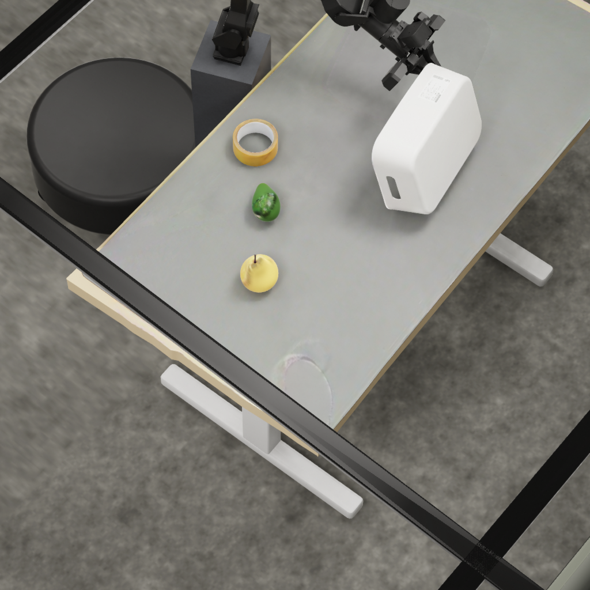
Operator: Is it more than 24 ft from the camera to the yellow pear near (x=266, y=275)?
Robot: No
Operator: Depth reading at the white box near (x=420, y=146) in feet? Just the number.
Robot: 12.1
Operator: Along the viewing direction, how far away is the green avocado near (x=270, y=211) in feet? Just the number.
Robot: 12.5
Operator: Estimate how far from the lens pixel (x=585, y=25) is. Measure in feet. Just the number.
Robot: 13.5
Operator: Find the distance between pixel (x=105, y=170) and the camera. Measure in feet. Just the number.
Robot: 15.0
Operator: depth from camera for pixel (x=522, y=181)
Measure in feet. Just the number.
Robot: 12.8
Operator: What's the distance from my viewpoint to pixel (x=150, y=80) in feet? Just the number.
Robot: 15.4
